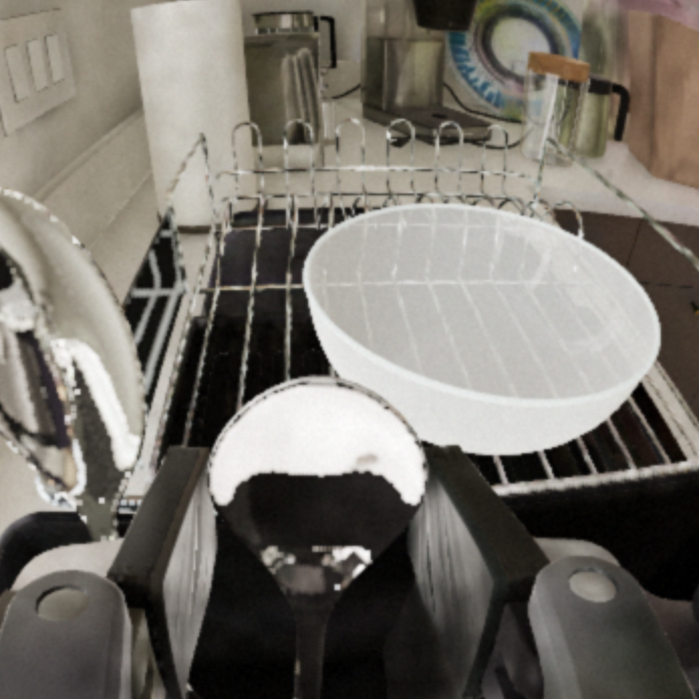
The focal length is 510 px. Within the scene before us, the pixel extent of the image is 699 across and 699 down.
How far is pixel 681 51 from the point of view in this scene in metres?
0.720

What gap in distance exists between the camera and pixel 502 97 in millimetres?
1122

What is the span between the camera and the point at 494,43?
109.1 centimetres

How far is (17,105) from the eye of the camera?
41.2 centimetres

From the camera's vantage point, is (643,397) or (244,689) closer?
(244,689)

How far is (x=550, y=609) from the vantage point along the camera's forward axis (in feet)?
0.129

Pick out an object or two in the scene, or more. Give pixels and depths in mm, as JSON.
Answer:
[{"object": "dish rack", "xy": [262, 335], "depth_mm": 353}, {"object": "paper bag", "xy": [695, 117], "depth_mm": 796}, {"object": "coffee maker", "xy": [393, 21], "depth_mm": 877}, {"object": "spoon", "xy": [343, 500], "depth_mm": 85}]

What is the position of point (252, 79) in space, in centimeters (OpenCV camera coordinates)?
(-14.1, -42.7, 71.7)

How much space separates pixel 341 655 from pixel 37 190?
1.818 feet

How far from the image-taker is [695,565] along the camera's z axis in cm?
13.2

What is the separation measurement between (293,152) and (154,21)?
13.18 inches

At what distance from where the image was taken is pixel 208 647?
146mm

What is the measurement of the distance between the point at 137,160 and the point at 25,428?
0.774 m

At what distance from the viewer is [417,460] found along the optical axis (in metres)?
0.070

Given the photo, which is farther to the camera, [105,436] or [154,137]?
[154,137]

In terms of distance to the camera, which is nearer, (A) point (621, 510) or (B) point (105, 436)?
(B) point (105, 436)

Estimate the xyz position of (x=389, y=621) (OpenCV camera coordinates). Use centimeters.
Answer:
(1.4, 8.3, 14.1)
